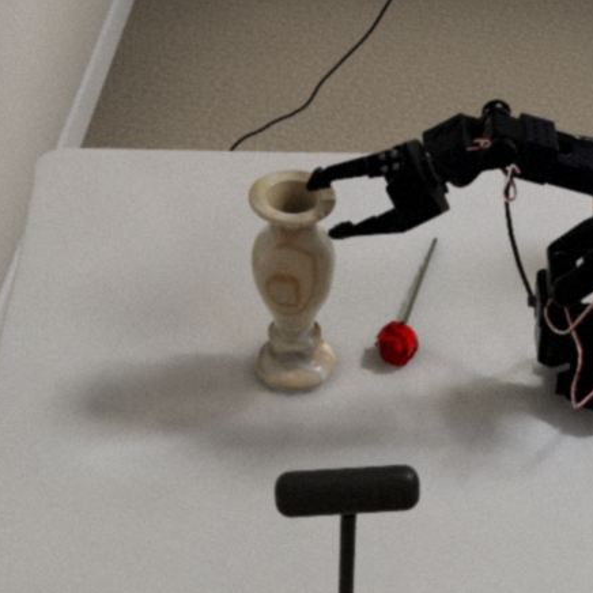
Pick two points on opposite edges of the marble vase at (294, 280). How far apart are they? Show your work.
True span ≈ 6.8 cm
Endpoints: (254, 280), (332, 280)
Span in the image = 332 - 254 = 78 px
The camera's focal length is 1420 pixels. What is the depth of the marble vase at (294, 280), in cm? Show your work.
Distance from the camera = focal length × true span / span in the image = 1420 × 6.8 / 78 = 123.8 cm
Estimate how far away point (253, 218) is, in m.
1.493
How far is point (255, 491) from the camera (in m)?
1.219
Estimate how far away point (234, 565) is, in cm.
116.0
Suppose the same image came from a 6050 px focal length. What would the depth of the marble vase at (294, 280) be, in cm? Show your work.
Distance from the camera = focal length × true span / span in the image = 6050 × 6.8 / 78 = 527.4 cm
